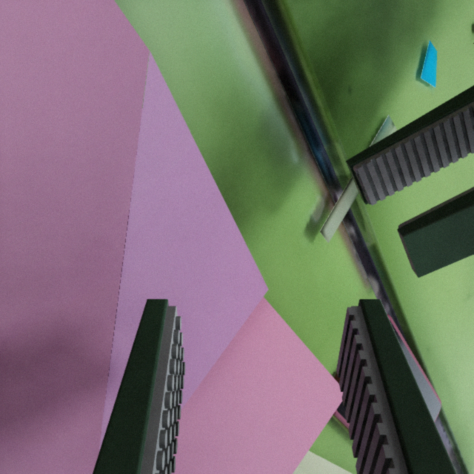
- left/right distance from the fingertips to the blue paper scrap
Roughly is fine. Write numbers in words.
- Right by four inches.
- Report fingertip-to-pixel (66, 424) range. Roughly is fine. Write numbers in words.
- Three inches.
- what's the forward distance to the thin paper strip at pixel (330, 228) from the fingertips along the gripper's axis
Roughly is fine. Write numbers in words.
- Five inches.
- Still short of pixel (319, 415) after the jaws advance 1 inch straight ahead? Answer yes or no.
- Yes.
